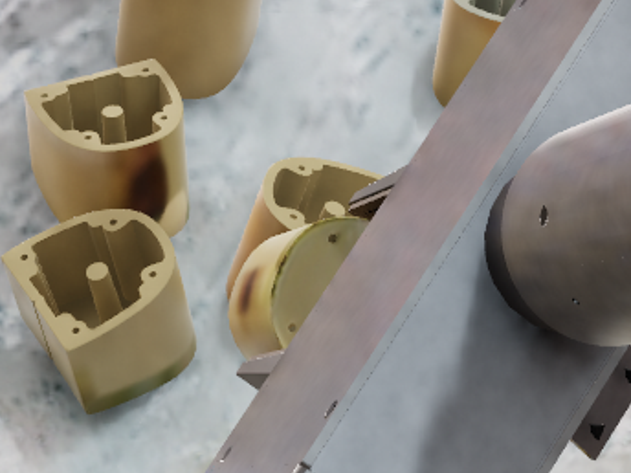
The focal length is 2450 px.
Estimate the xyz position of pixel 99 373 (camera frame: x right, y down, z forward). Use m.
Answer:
(-0.065, 0.041, 0.740)

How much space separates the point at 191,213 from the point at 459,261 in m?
0.33

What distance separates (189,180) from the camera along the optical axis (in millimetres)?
827

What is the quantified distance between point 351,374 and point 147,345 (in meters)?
0.27

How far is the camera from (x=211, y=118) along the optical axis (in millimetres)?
843

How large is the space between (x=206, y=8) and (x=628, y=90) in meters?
0.34

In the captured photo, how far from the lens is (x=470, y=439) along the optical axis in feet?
1.59

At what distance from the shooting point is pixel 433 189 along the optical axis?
530 millimetres

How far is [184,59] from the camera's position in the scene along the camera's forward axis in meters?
0.84

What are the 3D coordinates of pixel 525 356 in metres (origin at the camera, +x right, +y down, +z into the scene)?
(0.042, 0.024, 0.490)

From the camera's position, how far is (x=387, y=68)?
864 mm

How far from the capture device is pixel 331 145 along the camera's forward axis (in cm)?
83.9

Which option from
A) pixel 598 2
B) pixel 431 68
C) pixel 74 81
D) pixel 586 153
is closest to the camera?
pixel 586 153

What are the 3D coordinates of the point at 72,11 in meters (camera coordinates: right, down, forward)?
(-0.086, -0.080, 0.870)

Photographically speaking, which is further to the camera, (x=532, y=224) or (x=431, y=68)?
(x=431, y=68)

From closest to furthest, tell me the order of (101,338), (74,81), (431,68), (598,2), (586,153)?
(586,153) < (598,2) < (101,338) < (74,81) < (431,68)

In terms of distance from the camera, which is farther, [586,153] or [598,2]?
[598,2]

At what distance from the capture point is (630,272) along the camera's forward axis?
418 mm

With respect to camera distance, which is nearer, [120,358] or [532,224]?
[532,224]

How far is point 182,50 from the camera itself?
0.83 meters

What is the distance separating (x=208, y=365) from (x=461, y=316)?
0.29 metres

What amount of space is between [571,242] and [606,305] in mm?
13

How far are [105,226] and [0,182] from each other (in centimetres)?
7.4
